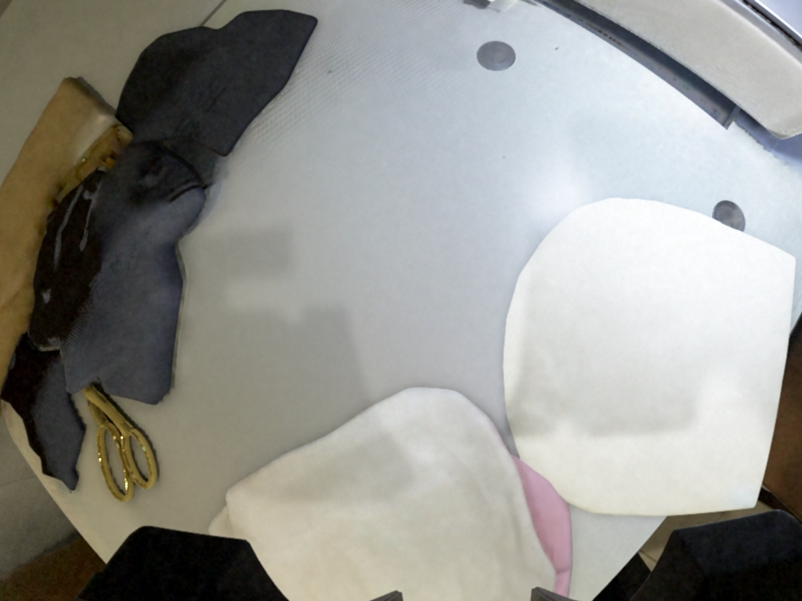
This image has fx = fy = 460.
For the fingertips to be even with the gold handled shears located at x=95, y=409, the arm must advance 5.2 inches.
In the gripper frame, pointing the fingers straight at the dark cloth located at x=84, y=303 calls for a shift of 10.9 inches left and 3.0 inches up.
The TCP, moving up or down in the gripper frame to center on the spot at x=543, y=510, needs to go 1.7 inches down.
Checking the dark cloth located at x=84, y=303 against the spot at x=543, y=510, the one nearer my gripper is the spot at x=543, y=510.
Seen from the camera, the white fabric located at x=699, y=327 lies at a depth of 9.8 inches.
